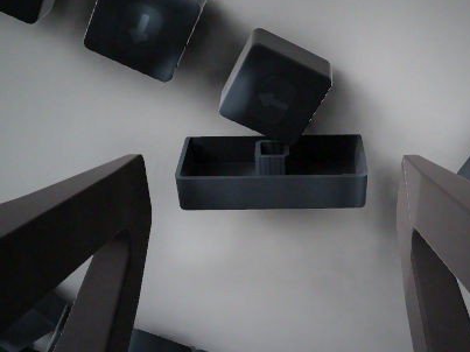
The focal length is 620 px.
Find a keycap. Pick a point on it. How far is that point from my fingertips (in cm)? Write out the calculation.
Where the fingertips would meet: pixel (273, 184), depth: about 11.3 cm
Keycap: pixel (272, 93), depth: about 10.9 cm
Ahead = object depth - fingertip depth = 10.9 - 11.3 = -0.4 cm
Right of the fingertips: about 0.0 cm
Down from the fingertips: about -1.6 cm
Total distance = sqrt(ahead^2 + right^2 + down^2) = sqrt((-0.4)^2 + 0.0^2 + (-1.6)^2) = 1.6 cm
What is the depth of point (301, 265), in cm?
14.3
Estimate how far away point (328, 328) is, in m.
0.154
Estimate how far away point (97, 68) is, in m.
0.116
